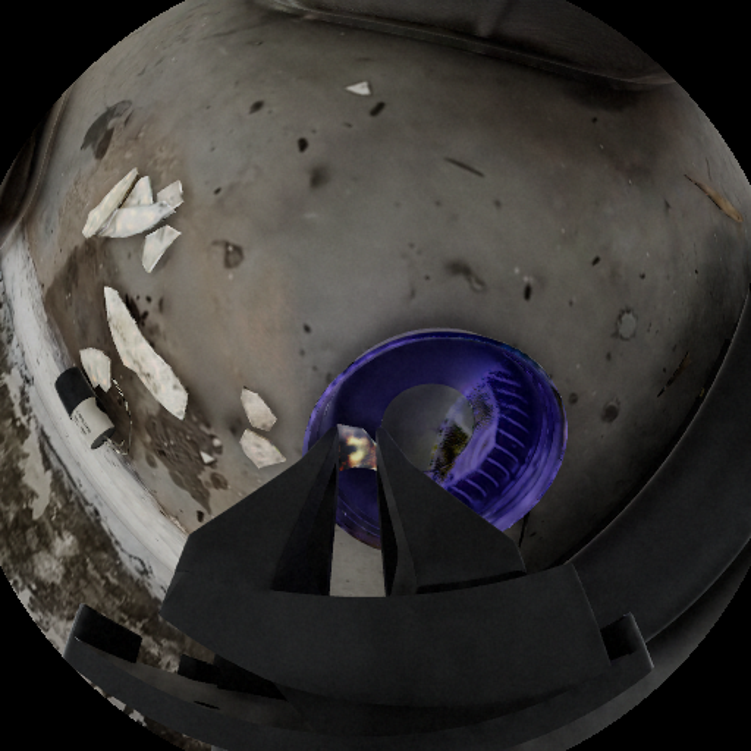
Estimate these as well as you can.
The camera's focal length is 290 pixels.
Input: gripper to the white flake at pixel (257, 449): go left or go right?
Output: left
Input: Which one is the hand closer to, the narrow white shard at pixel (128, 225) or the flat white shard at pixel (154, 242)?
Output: flat white shard
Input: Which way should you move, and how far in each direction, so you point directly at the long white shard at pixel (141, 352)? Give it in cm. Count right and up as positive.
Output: -13, +3
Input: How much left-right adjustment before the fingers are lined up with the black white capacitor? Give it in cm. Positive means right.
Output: -19
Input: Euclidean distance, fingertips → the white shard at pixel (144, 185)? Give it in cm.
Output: 19
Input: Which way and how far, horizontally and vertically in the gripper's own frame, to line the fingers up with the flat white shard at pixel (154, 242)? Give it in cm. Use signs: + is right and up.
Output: -11, +9
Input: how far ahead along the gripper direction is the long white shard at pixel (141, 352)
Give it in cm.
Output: 4
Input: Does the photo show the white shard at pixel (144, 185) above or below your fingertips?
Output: above
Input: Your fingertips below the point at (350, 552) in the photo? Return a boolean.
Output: false
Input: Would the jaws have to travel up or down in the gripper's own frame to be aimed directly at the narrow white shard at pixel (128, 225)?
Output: up
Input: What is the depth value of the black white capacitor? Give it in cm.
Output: 13
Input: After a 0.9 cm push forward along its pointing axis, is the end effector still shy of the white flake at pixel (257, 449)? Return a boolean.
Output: true
